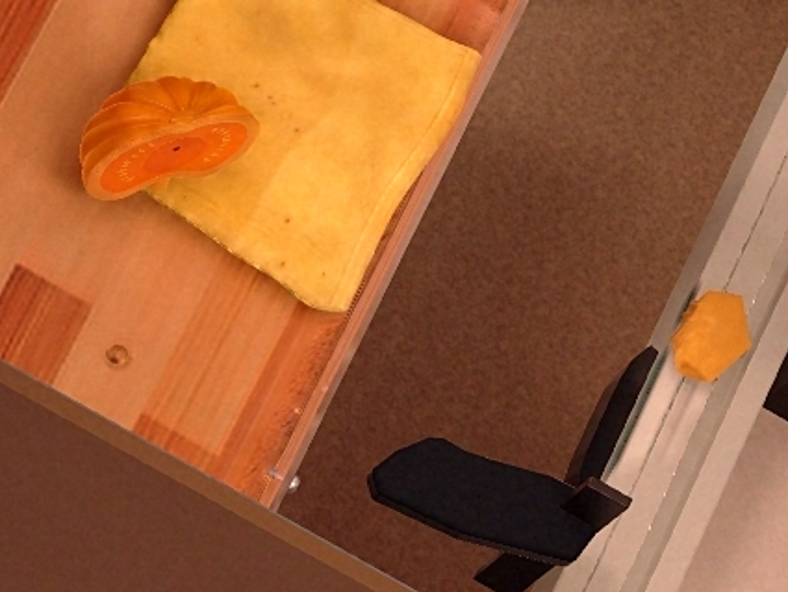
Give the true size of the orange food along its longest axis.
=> approximately 0.06 m
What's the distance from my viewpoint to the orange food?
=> approximately 1.76 m
